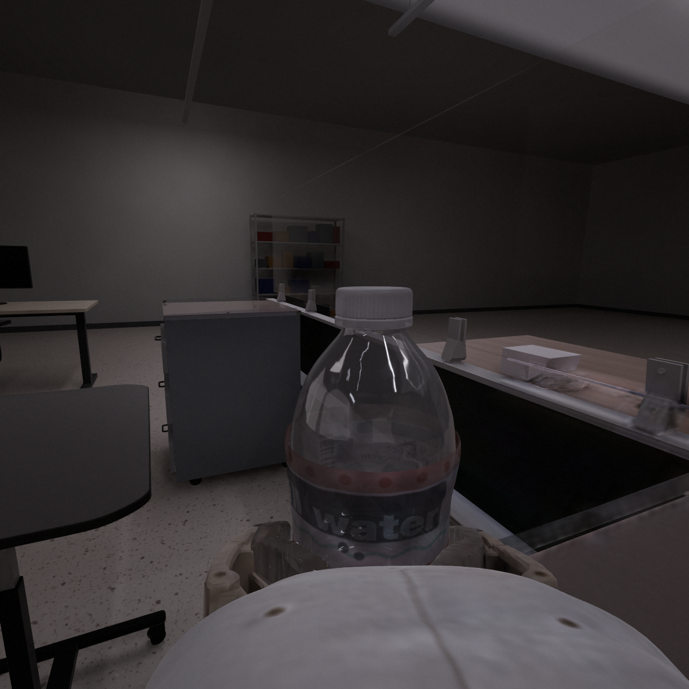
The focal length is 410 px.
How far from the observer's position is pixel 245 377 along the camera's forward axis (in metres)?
2.008

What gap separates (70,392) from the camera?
100.8cm

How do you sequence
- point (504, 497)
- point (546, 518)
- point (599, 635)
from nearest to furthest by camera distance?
1. point (599, 635)
2. point (546, 518)
3. point (504, 497)

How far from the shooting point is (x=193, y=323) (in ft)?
6.118

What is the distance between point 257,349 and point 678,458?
165.3 centimetres

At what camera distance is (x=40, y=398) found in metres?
0.962

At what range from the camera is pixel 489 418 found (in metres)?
1.111

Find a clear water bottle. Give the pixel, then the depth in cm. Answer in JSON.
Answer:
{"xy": [340, 471], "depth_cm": 13.1}

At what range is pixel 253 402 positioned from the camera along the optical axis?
6.719 feet

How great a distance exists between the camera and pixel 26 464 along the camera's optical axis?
0.653 meters

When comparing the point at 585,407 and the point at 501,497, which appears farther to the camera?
the point at 501,497

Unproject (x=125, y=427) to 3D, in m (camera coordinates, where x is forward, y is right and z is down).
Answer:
(0.803, -0.428, 0.162)

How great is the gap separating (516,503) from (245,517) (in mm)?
1227

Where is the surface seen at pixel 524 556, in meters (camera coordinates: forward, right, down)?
(0.128, 0.056, 0.066)

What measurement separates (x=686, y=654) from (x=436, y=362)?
101.7 centimetres

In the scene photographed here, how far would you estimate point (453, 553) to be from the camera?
124mm

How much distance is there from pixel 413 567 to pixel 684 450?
806mm
